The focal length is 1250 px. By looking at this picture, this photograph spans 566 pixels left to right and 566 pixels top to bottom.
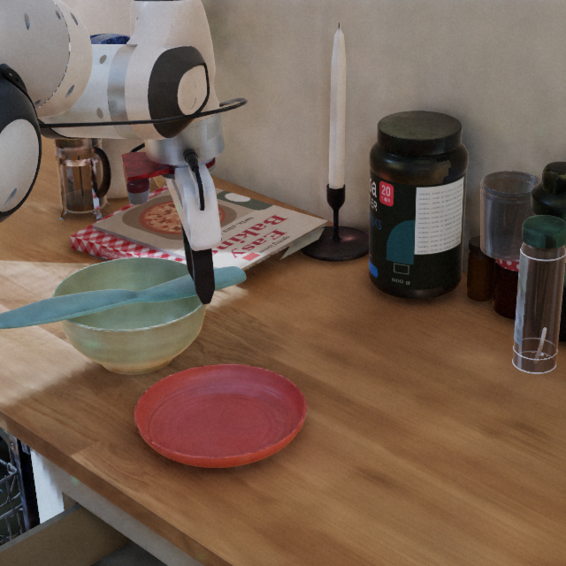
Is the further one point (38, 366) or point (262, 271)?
point (262, 271)

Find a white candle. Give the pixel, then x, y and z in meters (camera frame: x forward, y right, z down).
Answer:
[338,171], at (1.796, 0.079, -0.160)

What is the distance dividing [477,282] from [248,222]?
38.0 centimetres

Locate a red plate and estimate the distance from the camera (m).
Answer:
(176, 409), 1.468 m

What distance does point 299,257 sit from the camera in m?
1.83

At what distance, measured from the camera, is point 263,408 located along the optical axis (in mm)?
1466

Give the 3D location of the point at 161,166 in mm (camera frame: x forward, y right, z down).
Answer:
(1380, -134, -128)

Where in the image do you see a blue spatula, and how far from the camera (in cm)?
(51, 309), 148.0 cm

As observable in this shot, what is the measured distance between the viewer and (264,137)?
1990 millimetres

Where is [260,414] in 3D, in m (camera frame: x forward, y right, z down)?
(1.454, -0.026, 0.152)

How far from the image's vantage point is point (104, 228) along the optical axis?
6.135 feet

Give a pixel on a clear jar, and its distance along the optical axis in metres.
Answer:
(529,341), 1.506 metres

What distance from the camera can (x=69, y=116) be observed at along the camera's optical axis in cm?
126.4

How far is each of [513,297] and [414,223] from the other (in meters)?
0.16

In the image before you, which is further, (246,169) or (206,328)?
(246,169)

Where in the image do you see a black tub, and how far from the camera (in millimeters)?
[427,212], 1637 millimeters

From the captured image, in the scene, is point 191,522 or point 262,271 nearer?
point 191,522

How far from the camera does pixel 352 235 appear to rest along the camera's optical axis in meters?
1.87

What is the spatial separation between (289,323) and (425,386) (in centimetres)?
23.0

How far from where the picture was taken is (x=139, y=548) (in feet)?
5.07

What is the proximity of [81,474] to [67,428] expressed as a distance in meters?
0.08

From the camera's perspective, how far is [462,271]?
1.78 m
